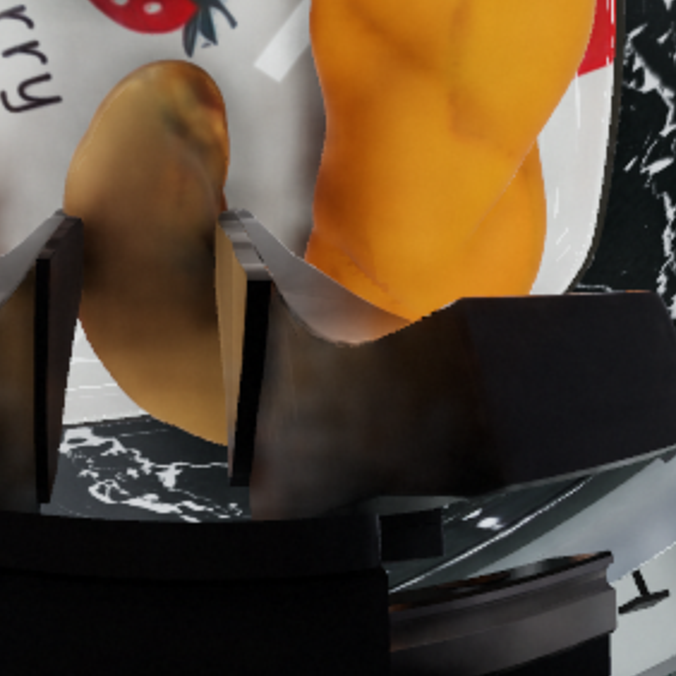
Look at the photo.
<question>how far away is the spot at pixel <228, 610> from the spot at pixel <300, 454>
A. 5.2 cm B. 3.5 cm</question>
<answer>A</answer>
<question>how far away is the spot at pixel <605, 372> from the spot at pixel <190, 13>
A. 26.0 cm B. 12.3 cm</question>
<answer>B</answer>
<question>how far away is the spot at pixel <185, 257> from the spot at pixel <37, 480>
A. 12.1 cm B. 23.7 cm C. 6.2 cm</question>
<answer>C</answer>
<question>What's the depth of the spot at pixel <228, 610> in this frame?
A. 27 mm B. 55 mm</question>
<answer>A</answer>
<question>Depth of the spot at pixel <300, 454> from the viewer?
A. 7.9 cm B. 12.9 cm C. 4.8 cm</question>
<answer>A</answer>
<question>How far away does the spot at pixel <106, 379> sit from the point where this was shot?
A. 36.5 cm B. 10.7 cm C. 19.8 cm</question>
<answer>C</answer>
